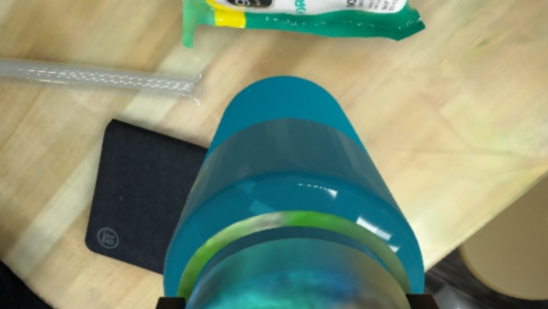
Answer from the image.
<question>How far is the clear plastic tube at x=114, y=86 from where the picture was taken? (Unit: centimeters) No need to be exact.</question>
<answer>33</answer>
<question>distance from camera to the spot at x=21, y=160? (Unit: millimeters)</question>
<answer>361</answer>
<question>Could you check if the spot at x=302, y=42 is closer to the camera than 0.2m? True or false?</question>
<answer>false</answer>
